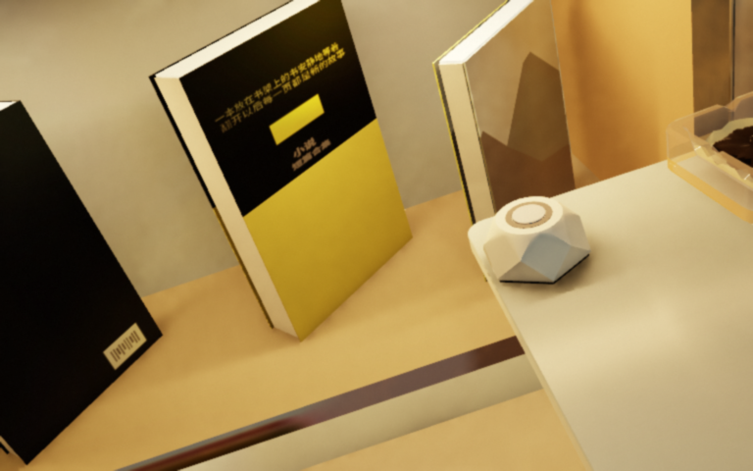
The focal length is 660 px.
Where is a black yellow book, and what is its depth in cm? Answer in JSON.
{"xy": [279, 183], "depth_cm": 55.2}
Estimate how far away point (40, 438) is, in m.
0.579
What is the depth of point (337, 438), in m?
0.912
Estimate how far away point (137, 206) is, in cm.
69.2
